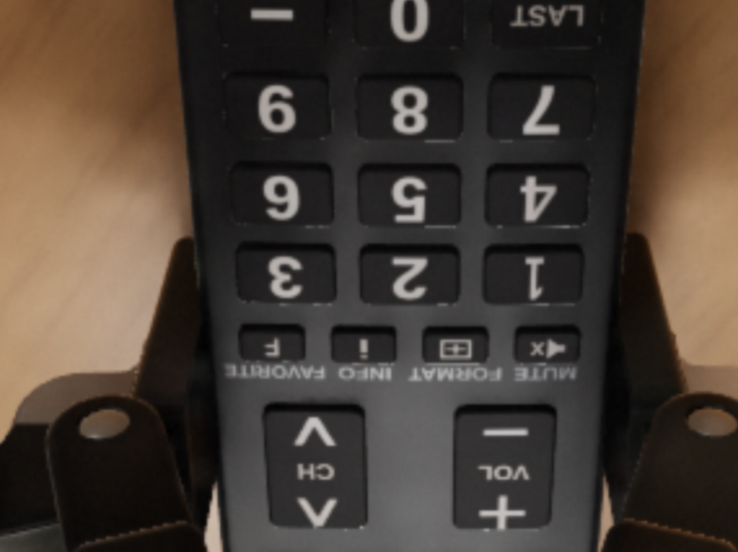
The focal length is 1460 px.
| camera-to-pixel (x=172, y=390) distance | 6.3 inches |
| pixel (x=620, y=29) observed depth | 5.9 inches |
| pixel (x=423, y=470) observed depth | 7.2 inches |
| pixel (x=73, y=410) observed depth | 6.0 inches |
